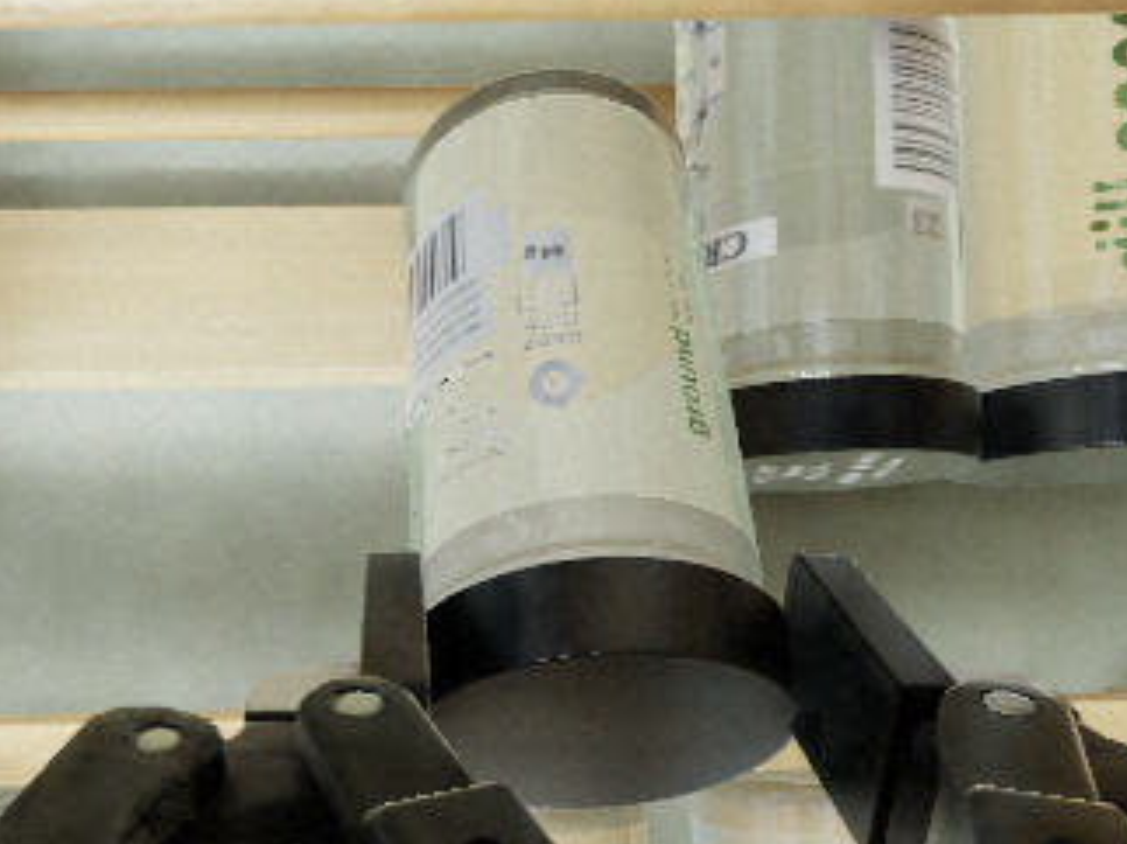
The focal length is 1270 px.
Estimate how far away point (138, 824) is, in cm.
10.4
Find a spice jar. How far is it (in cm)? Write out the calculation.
Location: (512, 288)
Endpoints: (406, 342), (716, 329)
Span in the image = sqrt((716 - 406)^2 + (342 - 329)^2) = 310 px
True span ≈ 4.5 cm
Distance = focal length * true span / span in the image = 1270 * 4.5 / 310 = 18.4 cm
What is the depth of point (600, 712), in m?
0.158
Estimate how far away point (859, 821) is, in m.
0.139
